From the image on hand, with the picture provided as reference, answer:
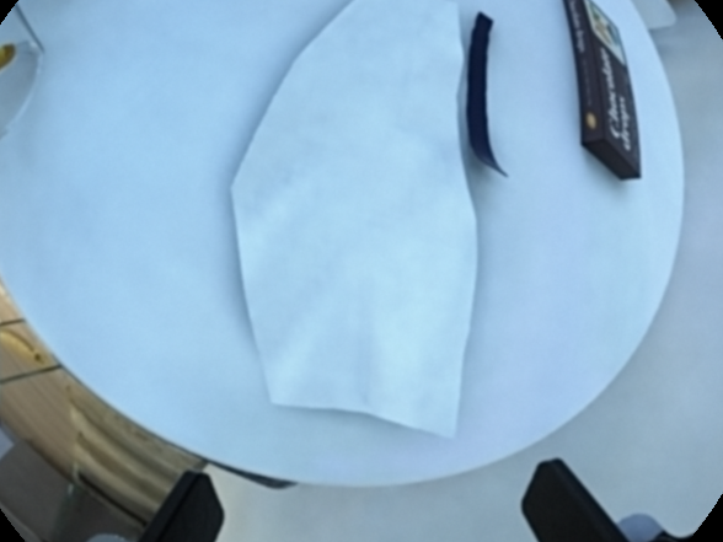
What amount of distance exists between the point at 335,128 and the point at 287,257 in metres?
0.048

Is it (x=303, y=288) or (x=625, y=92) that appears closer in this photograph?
(x=303, y=288)

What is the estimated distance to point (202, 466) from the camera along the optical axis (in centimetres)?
103.6

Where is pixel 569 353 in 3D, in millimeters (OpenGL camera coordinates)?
(133, -53, -153)

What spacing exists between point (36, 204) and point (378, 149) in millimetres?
150

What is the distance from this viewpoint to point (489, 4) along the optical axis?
113 millimetres

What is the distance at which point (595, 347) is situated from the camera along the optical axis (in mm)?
162

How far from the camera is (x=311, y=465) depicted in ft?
0.376

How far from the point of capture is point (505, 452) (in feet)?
0.488

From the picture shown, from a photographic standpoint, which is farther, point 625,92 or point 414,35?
point 625,92

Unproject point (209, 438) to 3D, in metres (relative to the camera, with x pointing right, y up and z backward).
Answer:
(-0.064, -0.072, -0.101)

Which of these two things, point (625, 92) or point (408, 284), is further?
point (625, 92)

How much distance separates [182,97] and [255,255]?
6.9cm

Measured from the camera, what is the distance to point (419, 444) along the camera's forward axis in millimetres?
128

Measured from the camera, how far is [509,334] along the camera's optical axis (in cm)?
13.4

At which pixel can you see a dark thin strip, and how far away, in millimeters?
(477, 118), 114 millimeters

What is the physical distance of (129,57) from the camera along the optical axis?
7.3 cm

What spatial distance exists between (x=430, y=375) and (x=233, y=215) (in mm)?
88

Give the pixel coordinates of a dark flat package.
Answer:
[603,113]
